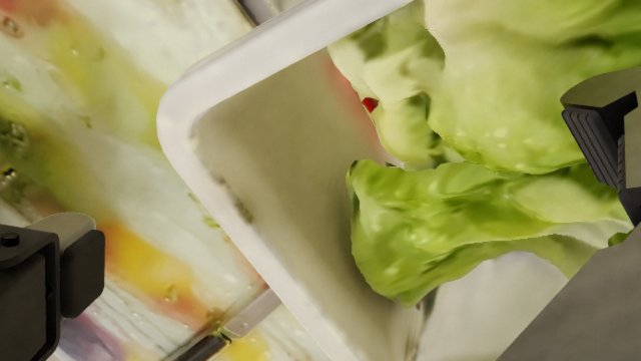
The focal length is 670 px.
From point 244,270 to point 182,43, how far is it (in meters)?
0.149

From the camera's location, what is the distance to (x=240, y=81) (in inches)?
7.82

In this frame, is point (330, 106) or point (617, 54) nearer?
point (617, 54)

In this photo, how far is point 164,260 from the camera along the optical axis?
0.417 m

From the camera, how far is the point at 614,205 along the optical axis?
231 mm

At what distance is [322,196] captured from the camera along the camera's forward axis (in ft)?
0.888

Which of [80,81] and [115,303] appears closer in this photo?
[80,81]

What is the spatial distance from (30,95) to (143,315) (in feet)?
0.558

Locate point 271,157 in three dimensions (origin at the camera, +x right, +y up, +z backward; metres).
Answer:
(-0.018, 0.008, -0.250)

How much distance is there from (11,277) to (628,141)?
0.126 m

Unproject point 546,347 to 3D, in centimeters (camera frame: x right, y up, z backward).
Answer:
(2.7, -2.0, -8.0)

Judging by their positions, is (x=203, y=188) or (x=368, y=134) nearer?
(x=203, y=188)

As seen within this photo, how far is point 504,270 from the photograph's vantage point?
0.304 metres

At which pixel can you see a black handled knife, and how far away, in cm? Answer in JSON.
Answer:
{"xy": [239, 327], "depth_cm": 43.2}

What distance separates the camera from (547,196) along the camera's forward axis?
0.806 feet

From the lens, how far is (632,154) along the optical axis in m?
0.111

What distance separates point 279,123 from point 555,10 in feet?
0.363

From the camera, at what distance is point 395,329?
288mm
